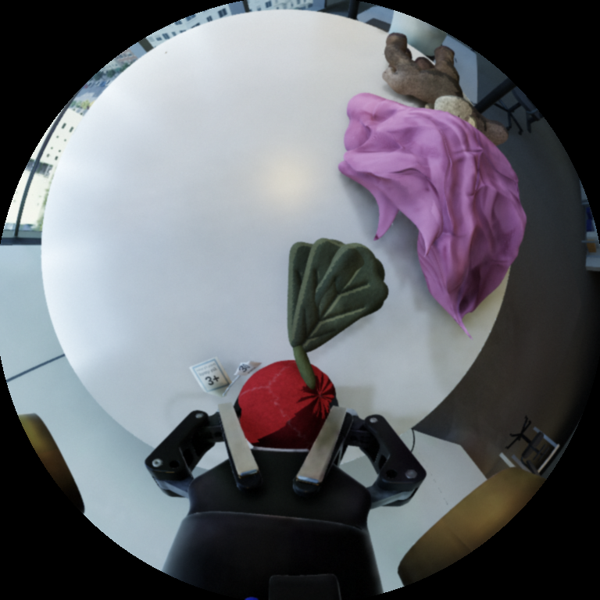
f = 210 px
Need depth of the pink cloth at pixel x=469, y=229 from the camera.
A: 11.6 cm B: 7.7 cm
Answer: A
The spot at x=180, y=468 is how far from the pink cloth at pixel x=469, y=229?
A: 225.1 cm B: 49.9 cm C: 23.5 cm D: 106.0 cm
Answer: C
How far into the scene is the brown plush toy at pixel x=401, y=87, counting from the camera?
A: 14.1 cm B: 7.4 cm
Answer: A
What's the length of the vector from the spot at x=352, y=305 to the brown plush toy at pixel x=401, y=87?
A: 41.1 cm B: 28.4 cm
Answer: B
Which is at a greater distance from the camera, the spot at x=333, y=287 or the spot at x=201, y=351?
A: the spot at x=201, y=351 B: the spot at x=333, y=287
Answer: A
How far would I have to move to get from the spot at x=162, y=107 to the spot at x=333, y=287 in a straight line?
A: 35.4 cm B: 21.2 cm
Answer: A
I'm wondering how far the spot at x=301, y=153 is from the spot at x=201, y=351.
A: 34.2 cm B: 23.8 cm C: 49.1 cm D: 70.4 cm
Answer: B
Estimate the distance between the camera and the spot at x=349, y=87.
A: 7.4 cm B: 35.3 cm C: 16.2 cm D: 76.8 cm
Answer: C
